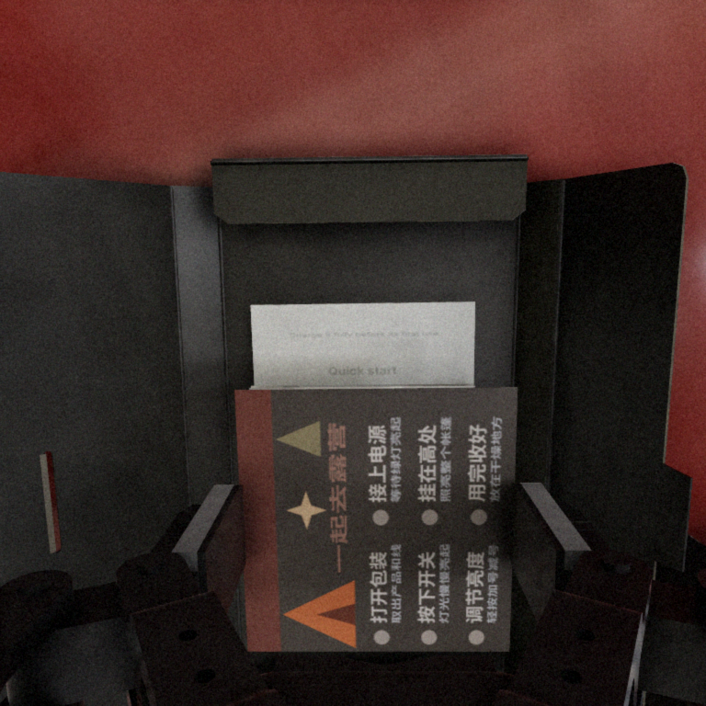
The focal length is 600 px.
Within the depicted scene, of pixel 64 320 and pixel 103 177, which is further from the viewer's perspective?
pixel 103 177

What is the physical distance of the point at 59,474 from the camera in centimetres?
16.2

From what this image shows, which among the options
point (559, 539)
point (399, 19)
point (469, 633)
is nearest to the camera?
point (559, 539)

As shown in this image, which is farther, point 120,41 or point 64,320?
point 120,41

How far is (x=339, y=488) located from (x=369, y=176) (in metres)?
0.09

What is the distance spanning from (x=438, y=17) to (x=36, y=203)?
124 mm

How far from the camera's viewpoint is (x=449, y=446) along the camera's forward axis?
14.7 cm

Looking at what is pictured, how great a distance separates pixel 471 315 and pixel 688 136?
84 mm

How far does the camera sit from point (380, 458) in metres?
0.15

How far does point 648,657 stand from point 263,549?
0.295 ft

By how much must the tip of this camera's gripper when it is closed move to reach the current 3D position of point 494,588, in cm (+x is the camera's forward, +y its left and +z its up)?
(0.1, -3.0, -1.8)

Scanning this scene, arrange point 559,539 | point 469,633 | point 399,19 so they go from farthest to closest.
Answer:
point 399,19, point 469,633, point 559,539

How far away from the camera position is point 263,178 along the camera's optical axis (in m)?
0.17

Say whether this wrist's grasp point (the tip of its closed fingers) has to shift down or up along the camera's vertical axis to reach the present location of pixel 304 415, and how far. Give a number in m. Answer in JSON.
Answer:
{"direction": "up", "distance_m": 0.027}

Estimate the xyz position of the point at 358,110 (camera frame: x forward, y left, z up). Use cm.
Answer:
(18.1, -0.2, 7.3)

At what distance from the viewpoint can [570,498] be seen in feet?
0.59

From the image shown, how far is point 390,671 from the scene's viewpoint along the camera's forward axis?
82 mm

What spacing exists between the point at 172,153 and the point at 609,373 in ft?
0.47

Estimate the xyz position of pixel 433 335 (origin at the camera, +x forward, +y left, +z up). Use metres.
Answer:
(0.188, -0.025, 0.006)

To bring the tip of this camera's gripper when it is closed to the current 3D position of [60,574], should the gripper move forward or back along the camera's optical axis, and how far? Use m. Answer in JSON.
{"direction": "back", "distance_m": 0.046}

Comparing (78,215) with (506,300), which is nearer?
(78,215)

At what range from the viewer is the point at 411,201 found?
0.561ft

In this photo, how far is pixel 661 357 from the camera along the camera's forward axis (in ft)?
0.48

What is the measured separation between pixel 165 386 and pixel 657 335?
5.47 inches

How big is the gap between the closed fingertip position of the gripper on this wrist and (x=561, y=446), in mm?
66

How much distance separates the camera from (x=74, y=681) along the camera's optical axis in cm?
10.0

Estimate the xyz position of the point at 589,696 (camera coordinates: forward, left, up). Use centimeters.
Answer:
(6.8, -2.7, -3.9)
